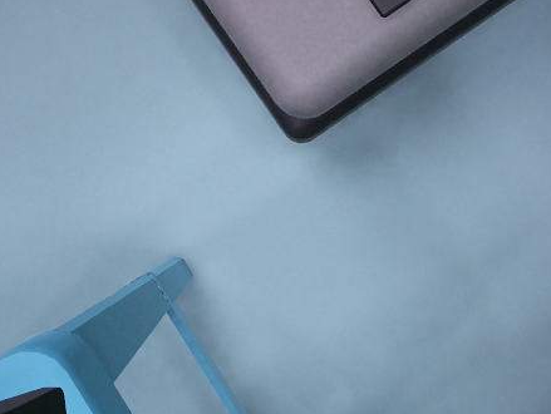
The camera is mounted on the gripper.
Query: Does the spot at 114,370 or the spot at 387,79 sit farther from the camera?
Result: The more distant is the spot at 387,79.
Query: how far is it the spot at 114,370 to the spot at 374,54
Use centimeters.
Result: About 41.7 cm, straight-line.
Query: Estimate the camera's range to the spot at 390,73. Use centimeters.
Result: Looks like 87.4 cm.
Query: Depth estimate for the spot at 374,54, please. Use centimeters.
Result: I'd say 79.3 cm.
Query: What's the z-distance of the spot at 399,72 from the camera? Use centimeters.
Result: It's about 87.9 cm away.
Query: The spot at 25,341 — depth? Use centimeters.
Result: Roughly 54.2 cm from the viewpoint.
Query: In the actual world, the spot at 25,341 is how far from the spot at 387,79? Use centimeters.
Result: Around 51.5 cm.
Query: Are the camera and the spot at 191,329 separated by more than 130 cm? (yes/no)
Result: No.
